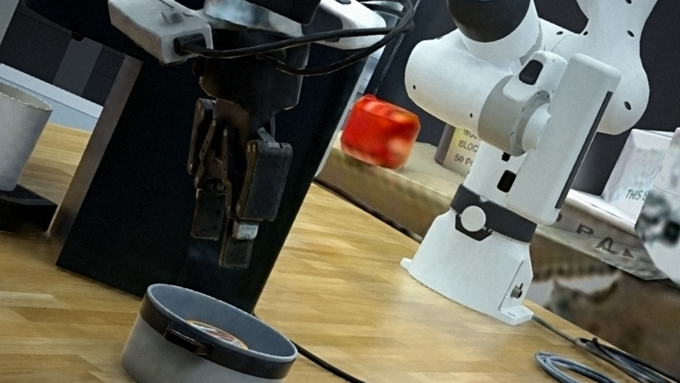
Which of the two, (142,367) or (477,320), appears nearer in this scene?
(142,367)

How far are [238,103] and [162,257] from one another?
30.0cm

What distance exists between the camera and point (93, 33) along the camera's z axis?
1.425 meters

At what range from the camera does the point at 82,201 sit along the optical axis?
1460 mm

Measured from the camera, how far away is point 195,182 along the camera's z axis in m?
1.292

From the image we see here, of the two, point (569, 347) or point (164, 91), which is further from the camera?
point (569, 347)

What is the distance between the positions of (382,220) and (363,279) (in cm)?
51.8

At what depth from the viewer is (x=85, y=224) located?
1.460m

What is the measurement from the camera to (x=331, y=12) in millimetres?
1179

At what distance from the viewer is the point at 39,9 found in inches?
56.39

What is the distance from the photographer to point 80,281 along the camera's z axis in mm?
1459

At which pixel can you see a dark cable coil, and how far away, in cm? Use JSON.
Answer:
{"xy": [626, 367], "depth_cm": 223.6}

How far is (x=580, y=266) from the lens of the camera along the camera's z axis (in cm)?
264.1

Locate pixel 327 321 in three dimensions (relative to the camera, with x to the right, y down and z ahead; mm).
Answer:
(-13, 136, 1754)

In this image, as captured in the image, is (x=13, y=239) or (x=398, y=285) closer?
(x=13, y=239)

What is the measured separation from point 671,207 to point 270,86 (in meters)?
1.457

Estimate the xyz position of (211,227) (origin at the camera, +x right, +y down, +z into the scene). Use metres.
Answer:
(-0.099, 0.028, 1.299)

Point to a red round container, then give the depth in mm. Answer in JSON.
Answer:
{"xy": [390, 143], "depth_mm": 2771}

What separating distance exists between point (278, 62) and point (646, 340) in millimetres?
1544
